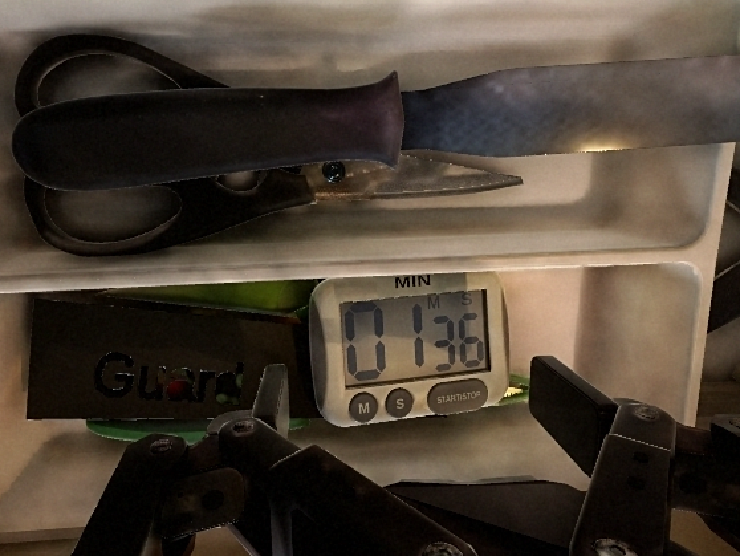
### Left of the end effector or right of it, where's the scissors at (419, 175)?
right

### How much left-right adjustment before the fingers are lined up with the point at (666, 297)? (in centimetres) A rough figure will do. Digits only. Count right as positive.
11

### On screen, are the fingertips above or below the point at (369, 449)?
above

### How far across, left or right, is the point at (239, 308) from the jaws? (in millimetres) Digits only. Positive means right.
-65

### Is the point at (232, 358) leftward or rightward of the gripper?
left

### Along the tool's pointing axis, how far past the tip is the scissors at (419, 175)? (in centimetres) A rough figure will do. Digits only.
3

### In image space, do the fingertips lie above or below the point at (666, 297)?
below

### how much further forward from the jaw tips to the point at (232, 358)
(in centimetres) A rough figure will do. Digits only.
2

